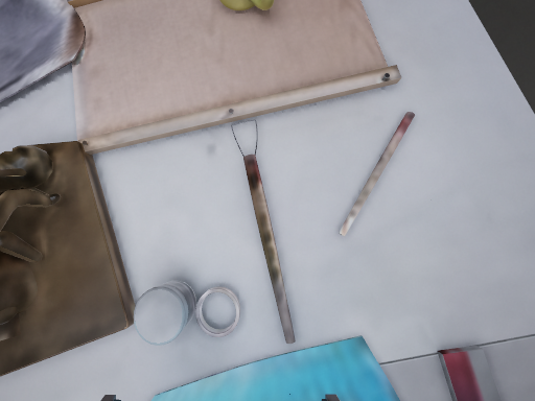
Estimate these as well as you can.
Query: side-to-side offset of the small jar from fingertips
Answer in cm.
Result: Left 7.1cm
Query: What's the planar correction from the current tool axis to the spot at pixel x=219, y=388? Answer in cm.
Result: Left 1.1cm; down 13.4cm
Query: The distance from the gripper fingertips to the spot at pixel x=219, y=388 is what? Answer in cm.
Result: Around 23.2cm
